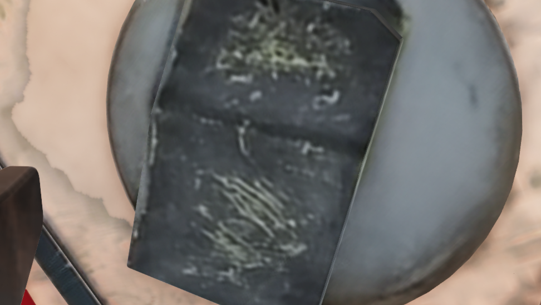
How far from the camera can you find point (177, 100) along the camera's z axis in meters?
0.231

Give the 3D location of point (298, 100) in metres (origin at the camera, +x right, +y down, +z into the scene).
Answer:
(0.008, -0.016, 0.222)

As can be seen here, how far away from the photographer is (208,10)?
0.722ft

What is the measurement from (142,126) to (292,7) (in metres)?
0.070

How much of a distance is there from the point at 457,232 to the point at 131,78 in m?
0.118

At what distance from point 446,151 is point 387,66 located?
0.035 m

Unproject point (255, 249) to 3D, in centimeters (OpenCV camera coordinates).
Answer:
(-0.5, 3.2, 24.0)

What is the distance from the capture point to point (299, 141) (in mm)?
226

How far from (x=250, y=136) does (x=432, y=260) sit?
0.235ft

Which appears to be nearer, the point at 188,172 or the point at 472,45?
the point at 472,45

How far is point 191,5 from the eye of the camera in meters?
0.221

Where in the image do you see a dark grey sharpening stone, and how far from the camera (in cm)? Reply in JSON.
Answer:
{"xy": [292, 175], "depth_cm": 22.9}

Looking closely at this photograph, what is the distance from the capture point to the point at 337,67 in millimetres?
216

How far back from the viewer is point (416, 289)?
243 mm

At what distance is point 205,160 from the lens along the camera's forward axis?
0.770 ft

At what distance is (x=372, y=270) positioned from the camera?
0.803 ft

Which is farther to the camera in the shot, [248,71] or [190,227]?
[190,227]
